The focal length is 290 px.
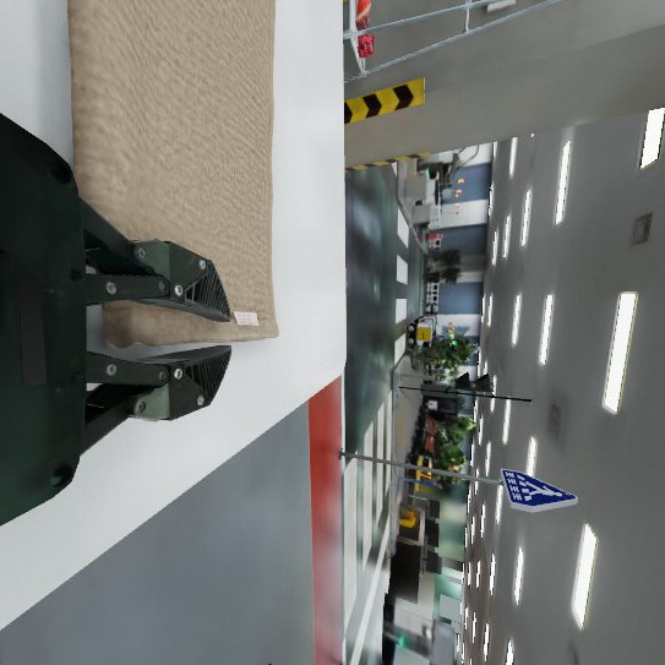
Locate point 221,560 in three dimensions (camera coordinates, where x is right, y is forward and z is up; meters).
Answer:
(-0.560, 1.333, -1.121)

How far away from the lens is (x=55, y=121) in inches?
5.23

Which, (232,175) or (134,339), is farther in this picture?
(232,175)

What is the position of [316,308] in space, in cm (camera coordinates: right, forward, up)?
(-2.7, 41.0, 3.1)

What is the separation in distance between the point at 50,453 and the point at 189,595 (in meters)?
1.648

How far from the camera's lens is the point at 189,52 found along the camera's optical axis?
7.67 inches

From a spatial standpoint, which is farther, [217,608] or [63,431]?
[217,608]

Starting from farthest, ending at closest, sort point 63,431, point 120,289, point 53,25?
1. point 53,25
2. point 120,289
3. point 63,431

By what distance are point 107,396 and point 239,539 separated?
5.917ft

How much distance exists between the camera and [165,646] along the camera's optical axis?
1037 millimetres

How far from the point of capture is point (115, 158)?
14.1 cm

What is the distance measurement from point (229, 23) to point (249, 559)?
2049 mm

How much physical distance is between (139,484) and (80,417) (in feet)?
0.440

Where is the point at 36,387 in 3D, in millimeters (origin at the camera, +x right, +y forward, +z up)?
(-64, 58, -12)

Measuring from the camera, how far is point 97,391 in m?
0.094

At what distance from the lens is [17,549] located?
0.374 feet

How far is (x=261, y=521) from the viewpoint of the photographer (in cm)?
166.4

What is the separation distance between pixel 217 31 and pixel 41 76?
0.464 feet

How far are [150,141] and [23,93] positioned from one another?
0.171ft

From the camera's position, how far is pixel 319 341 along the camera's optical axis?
1.378ft

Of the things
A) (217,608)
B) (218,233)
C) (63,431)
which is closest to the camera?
(63,431)

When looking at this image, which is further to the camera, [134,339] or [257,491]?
[257,491]

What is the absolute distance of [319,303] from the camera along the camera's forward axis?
1.371 feet
